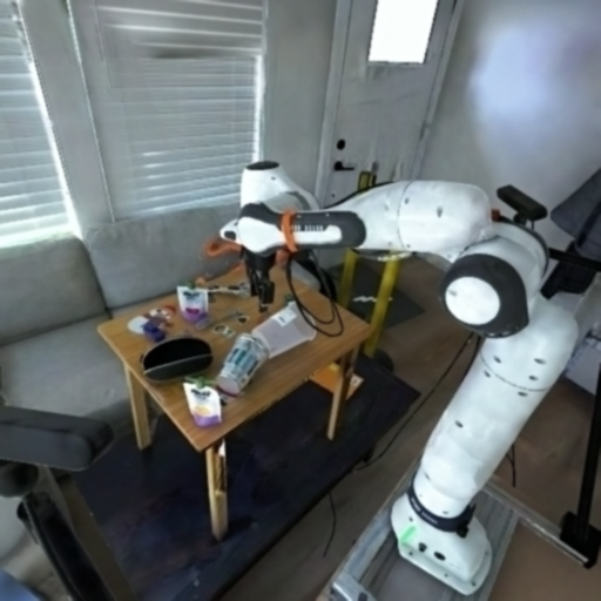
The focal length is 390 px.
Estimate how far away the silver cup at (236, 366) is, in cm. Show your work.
Physical span ≈ 14.4 cm
Edges: (219, 387), (259, 339)
Span in the image = √((259 - 219)² + (387 - 339)²) = 62 px
Distance from the camera = focal length · physical span / span in the image = 390 · 14.4 / 62 = 90.6 cm
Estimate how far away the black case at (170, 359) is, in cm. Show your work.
Physical span ≈ 16.5 cm
Edges: (143, 367), (211, 348)
Span in the image = √((211 - 143)² + (367 - 348)²) = 71 px
Distance from the camera = focal length · physical span / span in the image = 390 · 16.5 / 71 = 90.6 cm
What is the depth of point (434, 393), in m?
2.242
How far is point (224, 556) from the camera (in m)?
1.127
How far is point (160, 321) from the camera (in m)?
1.114
